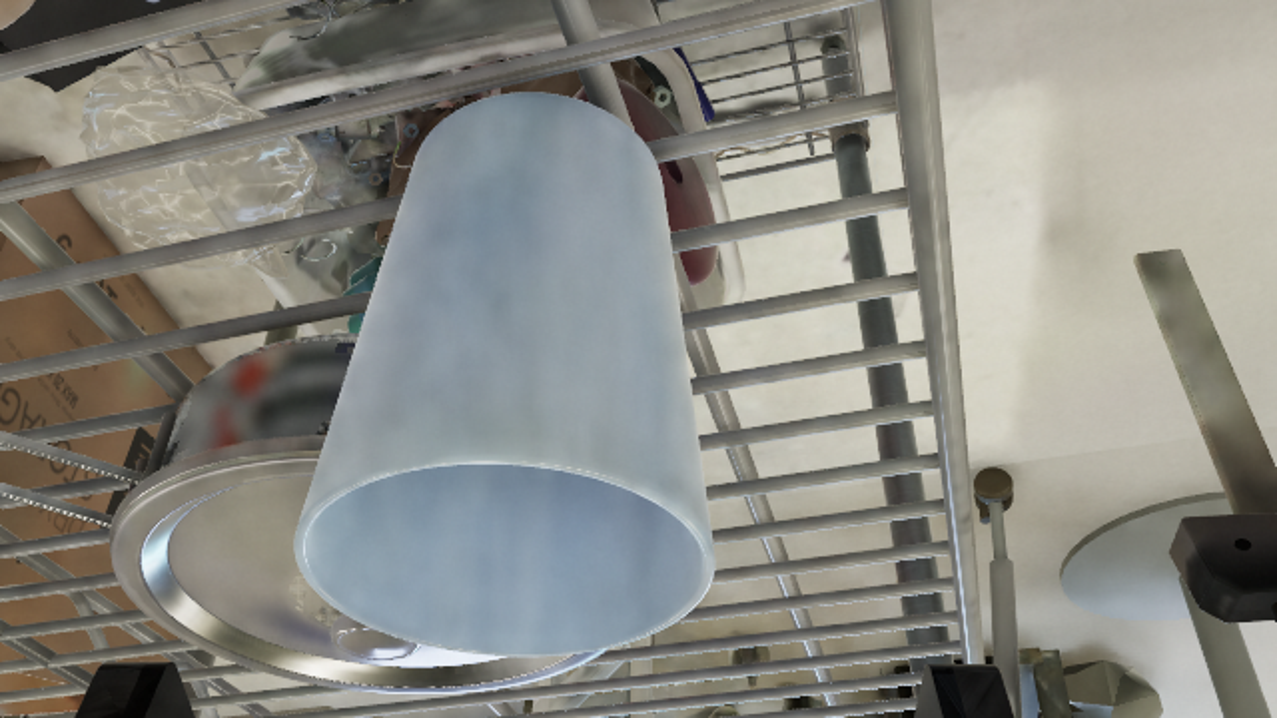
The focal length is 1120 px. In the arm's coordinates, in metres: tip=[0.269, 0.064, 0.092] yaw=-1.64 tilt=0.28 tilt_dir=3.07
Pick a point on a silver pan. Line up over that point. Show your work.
Silver pan: at (280, 395)
Where the gripper would land: (578, 230)
Error right in the image ≈ -0.051 m
Error up in the image ≈ -0.026 m
Image right, in the arm's axes = (cos(yaw), sin(yaw)) = (cos(-1.64), sin(-1.64)) = (-0.069, -0.998)
Image up, in the arm's axes = (-sin(yaw), cos(yaw)) = (0.998, -0.069)
Move = error right × image right + error up × image up = -0.051 × (-0.069, -0.998) + (-0.026) × (0.998, -0.069) = (-0.022, 0.053) m
Target = tip + move = (0.269, 0.064) + (-0.022, 0.053) = (0.247, 0.117) m
Length of the move = √((-0.022)² + 0.053²) = 0.057 m
Lined up before moving (within 0.02 m)? 0.057 ≥ 0.02, so no
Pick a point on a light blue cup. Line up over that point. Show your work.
Light blue cup: at (541, 371)
Where the gripper would land: (578, 230)
Error right in the image ≈ -0.001 m
Error up in the image ≈ 0.030 m (measured in the arm's xy plane; from this camera angle, the point appears below the landing spot)
Image right, in the arm's axes = (cos(yaw), sin(yaw)) = (cos(-1.64), sin(-1.64)) = (-0.069, -0.998)
Image up, in the arm's axes = (-sin(yaw), cos(yaw)) = (0.998, -0.069)
Move = error right × image right + error up × image up = -0.001 × (-0.069, -0.998) + 0.030 × (0.998, -0.069) = (0.030, -0.001) m
Target = tip + move = (0.269, 0.064) + (0.030, -0.001) = (0.299, 0.063) m
Length of the move = √(0.030² + (-0.001)²) = 0.030 m
Lined up before moving (within 0.02 m)? 0.030 ≥ 0.02, so no
